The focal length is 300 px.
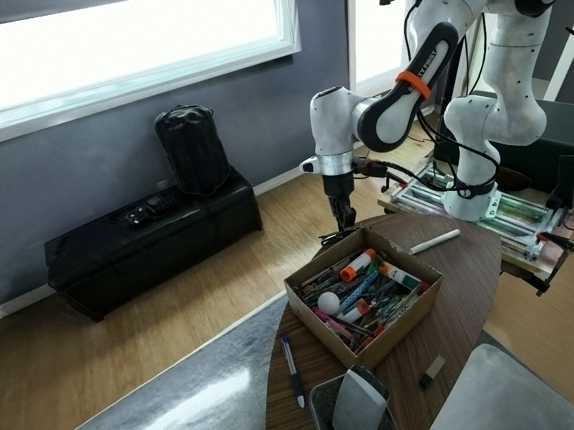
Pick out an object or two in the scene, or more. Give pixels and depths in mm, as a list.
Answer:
- mesh pen holder (321, 424): 436 mm
- rucksack (195, 163): 1790 mm

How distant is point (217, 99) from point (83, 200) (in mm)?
1057

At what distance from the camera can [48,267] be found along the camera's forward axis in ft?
5.527

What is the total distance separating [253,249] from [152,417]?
122.4 centimetres

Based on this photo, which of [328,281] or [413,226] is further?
[413,226]

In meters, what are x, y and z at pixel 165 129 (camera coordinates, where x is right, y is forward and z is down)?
(-0.664, 1.708, -0.474)

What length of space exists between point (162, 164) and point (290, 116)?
101.7 centimetres

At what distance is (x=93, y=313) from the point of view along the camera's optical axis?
6.067 feet

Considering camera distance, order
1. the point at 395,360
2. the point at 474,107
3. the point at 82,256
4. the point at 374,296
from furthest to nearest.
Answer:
1. the point at 82,256
2. the point at 474,107
3. the point at 374,296
4. the point at 395,360

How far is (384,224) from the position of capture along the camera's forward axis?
80.9 centimetres

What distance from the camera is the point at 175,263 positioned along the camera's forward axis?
1.994 metres

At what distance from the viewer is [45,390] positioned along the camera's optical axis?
5.374 feet

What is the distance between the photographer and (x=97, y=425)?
1.032 metres

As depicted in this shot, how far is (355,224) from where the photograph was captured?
2.706ft

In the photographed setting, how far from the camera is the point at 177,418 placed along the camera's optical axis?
0.980m

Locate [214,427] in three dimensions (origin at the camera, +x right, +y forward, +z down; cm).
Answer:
(-21.7, 93.3, 65.2)

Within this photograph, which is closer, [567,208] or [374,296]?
[374,296]

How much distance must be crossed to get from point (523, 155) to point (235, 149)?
1.797 metres
